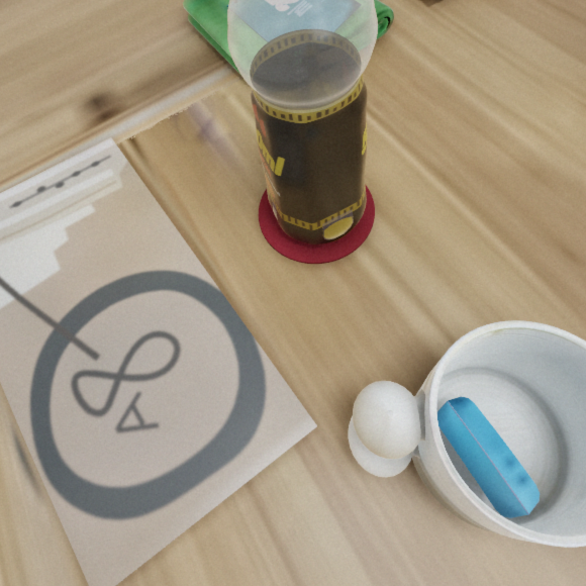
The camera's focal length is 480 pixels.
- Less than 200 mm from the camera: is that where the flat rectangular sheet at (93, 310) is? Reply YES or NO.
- NO
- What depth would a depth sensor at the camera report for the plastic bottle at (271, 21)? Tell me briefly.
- The depth of the plastic bottle at (271, 21) is 182 mm.
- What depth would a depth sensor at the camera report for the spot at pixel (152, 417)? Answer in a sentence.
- The z-distance from the camera to the spot at pixel (152, 417) is 330 mm.
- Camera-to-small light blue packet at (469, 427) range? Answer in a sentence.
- The distance from the camera to the small light blue packet at (469, 427) is 232 mm.
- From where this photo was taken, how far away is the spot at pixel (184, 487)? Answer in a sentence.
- Measured from the camera, the spot at pixel (184, 487) is 315 mm away.
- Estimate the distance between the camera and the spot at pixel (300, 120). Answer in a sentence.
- The camera is separated from the spot at pixel (300, 120) by 232 mm.
